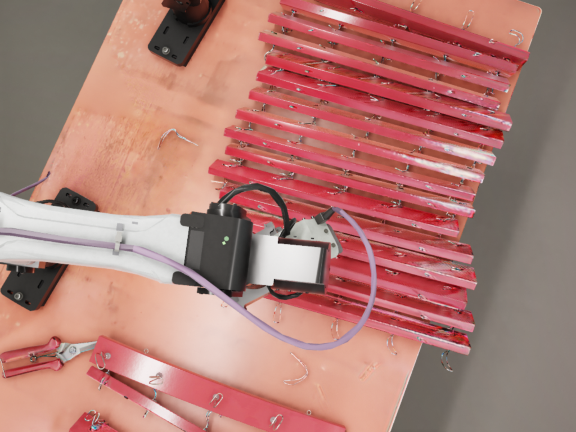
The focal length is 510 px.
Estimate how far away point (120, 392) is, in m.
0.779
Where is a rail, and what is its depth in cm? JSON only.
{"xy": [249, 177], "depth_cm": 81.8}
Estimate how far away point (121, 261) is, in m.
0.440
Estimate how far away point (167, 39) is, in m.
0.881
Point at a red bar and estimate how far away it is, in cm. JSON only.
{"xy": [160, 377], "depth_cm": 78.4}
